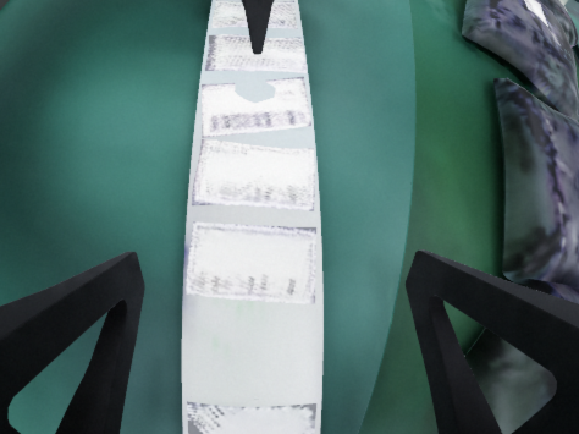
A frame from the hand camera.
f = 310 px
The camera is separated from the white label backing strip @ [215, 350] by 122 mm.
Relative to the camera, pixel [503, 429] sits at a depth of 117 mm.
From the lens, pixel [280, 283] is about 133 mm away.
The depth of the labelled black packet @ [505, 5] is 213 mm.
When pixel [131, 341] and pixel [309, 297] are compared by camera distance, the farther is pixel [309, 297].
